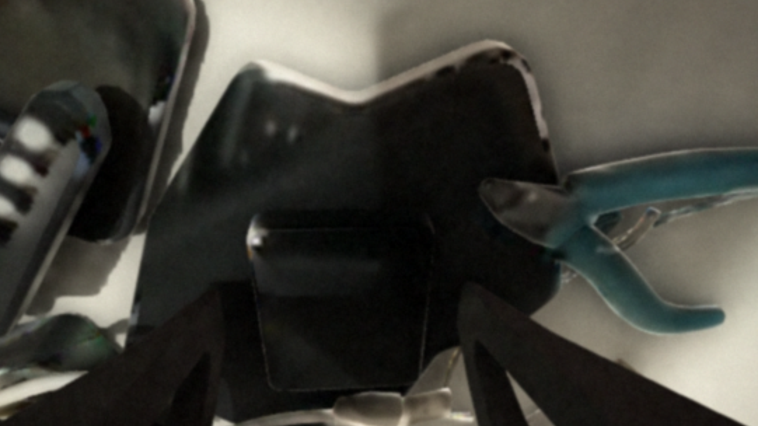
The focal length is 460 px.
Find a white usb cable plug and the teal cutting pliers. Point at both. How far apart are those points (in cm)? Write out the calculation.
White usb cable plug: pixel (355, 411), depth ~ 14.1 cm
Teal cutting pliers: pixel (706, 168), depth ~ 11.2 cm
Difference across the image ~ 11.1 cm
Depth difference = 14.1 - 11.2 = 2.9 cm
Distance = sqrt(difference across the image**2 + depth difference**2) = sqrt(11.1**2 + 2.9**2) = 11.5 cm
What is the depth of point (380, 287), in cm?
11.2
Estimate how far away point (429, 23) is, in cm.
9.9
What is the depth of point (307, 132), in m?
0.099
